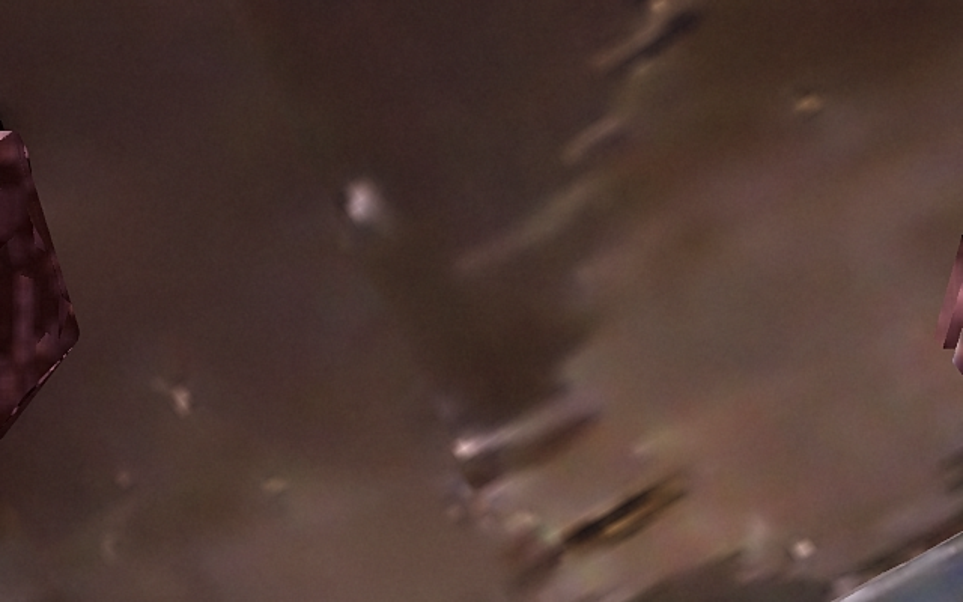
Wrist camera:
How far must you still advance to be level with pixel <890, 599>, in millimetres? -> 59mm.
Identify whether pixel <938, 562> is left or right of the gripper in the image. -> Right.
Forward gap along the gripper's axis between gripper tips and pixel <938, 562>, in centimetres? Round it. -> 6cm.
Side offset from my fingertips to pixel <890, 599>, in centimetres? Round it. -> Right: 8cm.
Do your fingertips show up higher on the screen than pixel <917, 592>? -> Yes.
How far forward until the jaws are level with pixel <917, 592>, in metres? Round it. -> 0.06m.
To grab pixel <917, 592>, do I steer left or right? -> Right.
